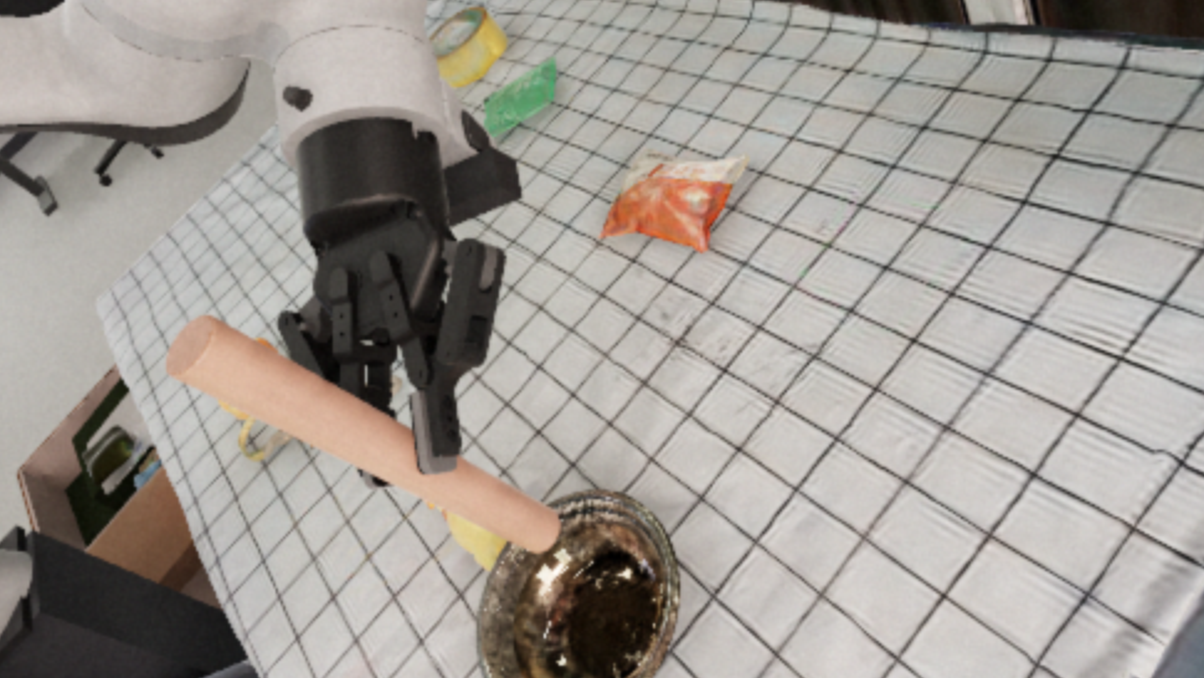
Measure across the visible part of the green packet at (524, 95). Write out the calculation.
True size ≈ 9.6 cm
Opposite edges: (484, 121), (555, 77)
Apparent size = √((555 - 484)² + (121 - 77)²) = 84 px
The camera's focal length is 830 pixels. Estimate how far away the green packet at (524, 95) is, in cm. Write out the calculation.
Distance from the camera = focal length × true size / apparent size = 830 × 9.6 / 84 = 94.9 cm
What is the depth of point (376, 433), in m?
0.360
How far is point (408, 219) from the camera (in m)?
0.405
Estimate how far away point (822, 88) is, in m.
0.679
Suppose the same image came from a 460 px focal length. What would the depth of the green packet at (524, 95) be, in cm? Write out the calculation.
Distance from the camera = focal length × true size / apparent size = 460 × 9.6 / 84 = 52.6 cm
